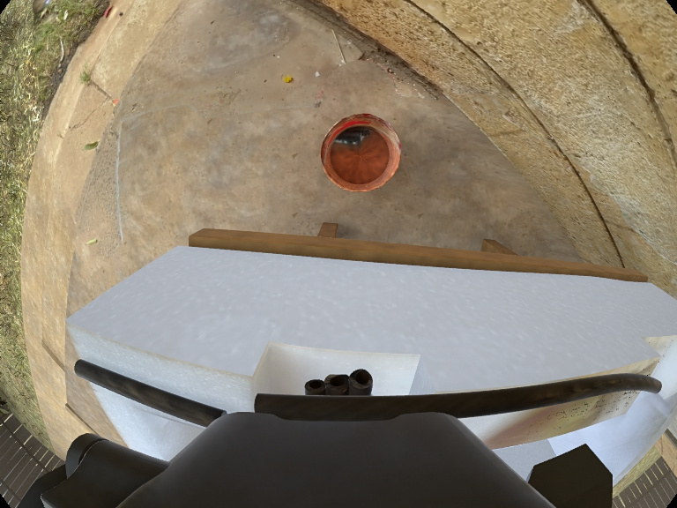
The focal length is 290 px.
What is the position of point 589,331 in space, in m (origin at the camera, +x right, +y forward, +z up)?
(0.178, 0.143, -0.055)

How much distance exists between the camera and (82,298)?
74.6 centimetres

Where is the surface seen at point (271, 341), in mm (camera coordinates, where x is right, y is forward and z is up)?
(-33, 134, -43)

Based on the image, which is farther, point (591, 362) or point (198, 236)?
point (198, 236)

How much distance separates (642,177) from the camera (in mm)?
187

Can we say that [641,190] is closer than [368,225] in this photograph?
Yes

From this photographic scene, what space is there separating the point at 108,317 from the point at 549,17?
40.4 cm

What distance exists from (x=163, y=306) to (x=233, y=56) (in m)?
0.615

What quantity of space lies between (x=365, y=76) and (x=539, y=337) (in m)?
0.572

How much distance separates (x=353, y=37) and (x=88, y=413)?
208.0 cm

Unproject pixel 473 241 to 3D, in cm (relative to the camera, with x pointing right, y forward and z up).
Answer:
(31.0, 60.5, 2.9)

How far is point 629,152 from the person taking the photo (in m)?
0.183

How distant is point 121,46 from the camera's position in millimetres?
641

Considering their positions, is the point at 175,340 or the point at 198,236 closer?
the point at 175,340

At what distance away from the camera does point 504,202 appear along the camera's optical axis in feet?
1.879

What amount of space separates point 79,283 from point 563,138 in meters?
1.345

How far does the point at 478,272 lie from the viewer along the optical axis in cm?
23.9

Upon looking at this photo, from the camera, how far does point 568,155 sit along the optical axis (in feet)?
1.006

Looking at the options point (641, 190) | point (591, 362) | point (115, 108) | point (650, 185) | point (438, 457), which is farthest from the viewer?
point (115, 108)

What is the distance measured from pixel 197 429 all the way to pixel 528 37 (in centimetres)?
49.6

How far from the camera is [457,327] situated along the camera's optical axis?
6.16 inches

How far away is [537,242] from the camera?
59.4 centimetres

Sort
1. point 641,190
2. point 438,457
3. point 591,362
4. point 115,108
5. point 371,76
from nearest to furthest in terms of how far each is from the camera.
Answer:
1. point 438,457
2. point 591,362
3. point 641,190
4. point 371,76
5. point 115,108
